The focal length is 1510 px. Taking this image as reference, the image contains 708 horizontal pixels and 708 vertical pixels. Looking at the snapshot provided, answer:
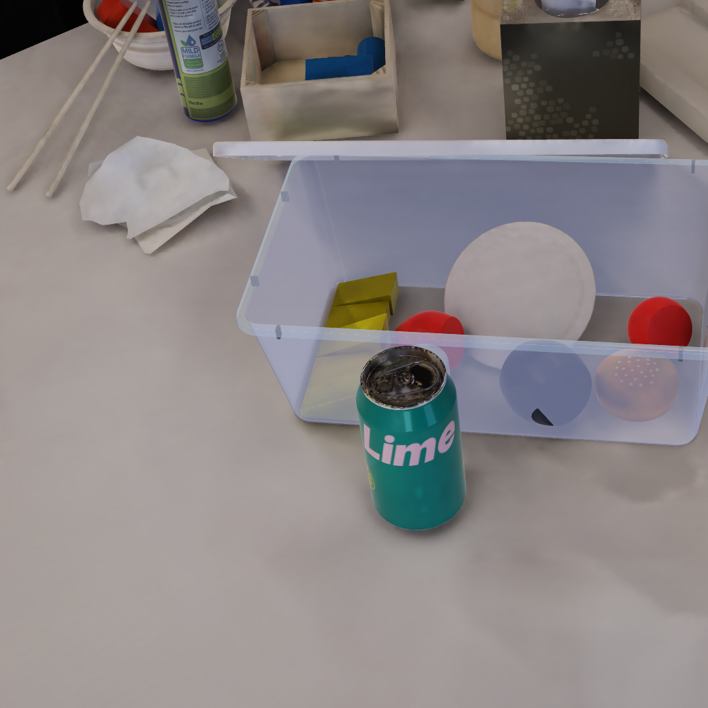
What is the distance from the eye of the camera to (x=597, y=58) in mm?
1210

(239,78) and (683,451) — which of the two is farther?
(239,78)

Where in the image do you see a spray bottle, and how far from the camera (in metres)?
[210,84], 1.346 metres

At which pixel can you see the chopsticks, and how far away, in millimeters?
(13,184), 1334 millimeters

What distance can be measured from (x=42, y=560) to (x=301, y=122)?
18.93 inches

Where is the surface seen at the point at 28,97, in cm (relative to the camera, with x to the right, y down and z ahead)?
(-31.0, -24.4, 144.1)

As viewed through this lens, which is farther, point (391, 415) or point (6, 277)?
point (6, 277)

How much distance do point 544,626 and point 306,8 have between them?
0.68m

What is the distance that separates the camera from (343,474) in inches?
41.51

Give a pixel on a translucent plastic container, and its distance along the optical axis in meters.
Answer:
[577,147], 1.072 meters

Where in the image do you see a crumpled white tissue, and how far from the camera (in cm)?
(180, 185), 127.1 cm

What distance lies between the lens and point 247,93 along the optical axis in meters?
1.30

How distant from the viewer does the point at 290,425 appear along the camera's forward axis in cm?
109.4

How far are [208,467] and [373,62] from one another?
45.9 centimetres

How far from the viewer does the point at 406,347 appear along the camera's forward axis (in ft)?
3.16

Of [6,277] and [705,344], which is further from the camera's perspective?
[6,277]

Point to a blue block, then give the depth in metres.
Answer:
[341,65], 1.308 metres

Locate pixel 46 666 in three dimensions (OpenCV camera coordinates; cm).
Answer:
(-19.7, 20.0, 96.7)

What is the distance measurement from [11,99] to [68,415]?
1.451 ft

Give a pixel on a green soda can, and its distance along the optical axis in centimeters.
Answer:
(397, 431), 93.4 centimeters

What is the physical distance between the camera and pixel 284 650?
95.5 cm

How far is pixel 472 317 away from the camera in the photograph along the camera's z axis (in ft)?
3.68

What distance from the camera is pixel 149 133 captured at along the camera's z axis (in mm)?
1376
